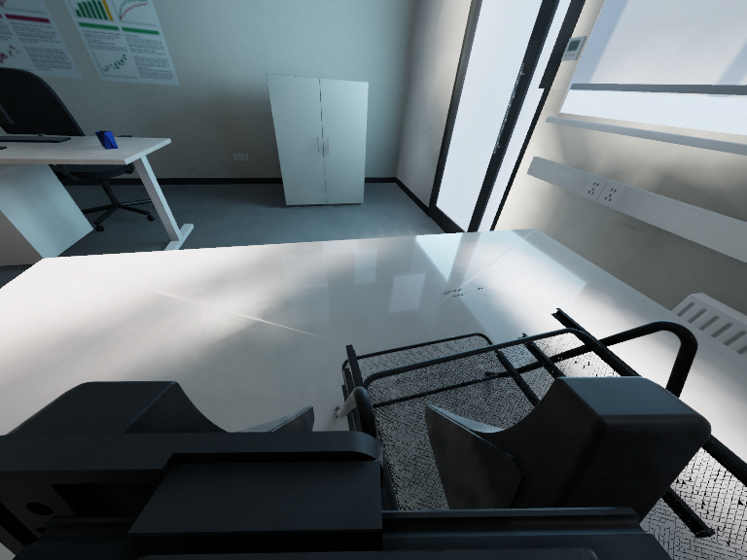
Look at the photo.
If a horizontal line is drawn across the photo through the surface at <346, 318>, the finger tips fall below it.
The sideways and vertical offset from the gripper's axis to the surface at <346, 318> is 5.5 centimeters left and 18.0 centimeters down.
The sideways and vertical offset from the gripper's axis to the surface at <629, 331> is 26.6 centimeters right and 1.8 centimeters down.
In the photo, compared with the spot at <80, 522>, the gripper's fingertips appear higher.
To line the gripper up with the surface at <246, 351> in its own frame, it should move 24.5 centimeters left and 19.3 centimeters down.
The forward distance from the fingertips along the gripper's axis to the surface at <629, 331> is 10.4 centimeters.
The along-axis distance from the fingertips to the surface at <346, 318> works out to 39.1 centimeters.
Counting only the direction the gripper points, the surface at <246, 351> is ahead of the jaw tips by 29.4 centimeters.
